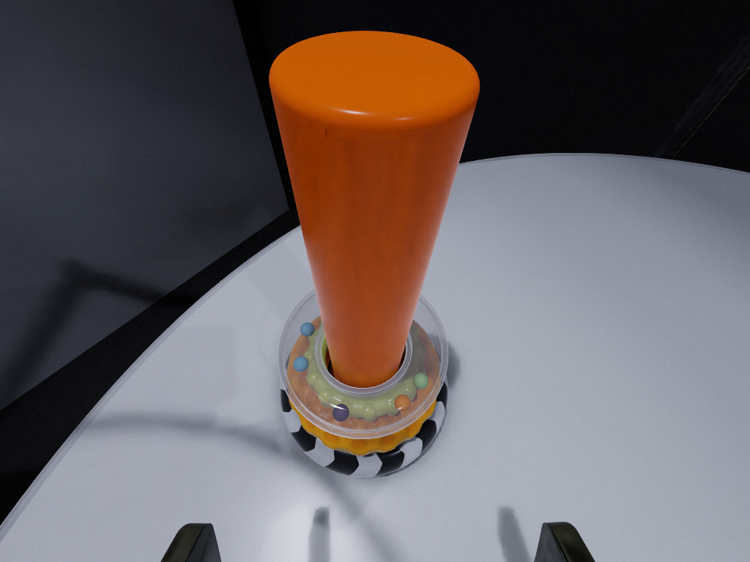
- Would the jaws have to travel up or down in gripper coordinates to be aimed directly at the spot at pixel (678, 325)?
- down
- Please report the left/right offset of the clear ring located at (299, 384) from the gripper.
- 3.4cm left
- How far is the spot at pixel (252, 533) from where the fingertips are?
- 11.7cm
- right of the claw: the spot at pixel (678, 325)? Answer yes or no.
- yes
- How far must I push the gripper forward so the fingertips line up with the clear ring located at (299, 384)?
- 4.3cm
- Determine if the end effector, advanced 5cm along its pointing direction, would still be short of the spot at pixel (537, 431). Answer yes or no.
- yes
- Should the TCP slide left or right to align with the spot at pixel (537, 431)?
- right
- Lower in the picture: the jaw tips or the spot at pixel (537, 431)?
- the jaw tips
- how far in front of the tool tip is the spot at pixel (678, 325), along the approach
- 14.8cm
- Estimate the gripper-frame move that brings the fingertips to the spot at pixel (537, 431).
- 10.2cm right, 5.7cm down, 8.6cm forward
